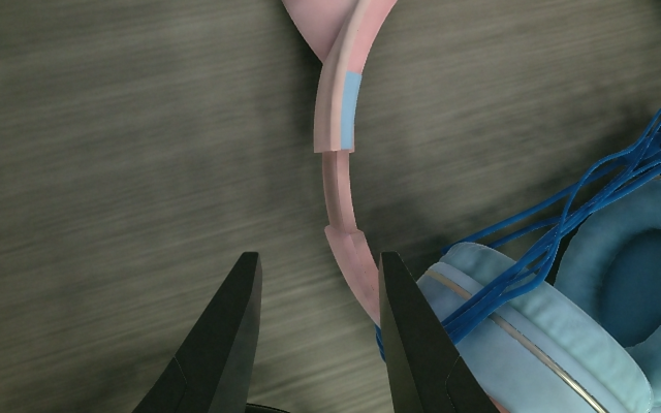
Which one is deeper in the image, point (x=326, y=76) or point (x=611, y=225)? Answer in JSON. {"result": "point (x=611, y=225)"}
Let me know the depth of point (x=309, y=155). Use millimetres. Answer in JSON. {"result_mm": 187}
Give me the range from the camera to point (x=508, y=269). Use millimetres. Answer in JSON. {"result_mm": 153}
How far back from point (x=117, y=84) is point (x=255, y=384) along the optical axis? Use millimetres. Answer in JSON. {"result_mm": 39}
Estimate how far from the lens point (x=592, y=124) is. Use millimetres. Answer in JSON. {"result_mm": 217}
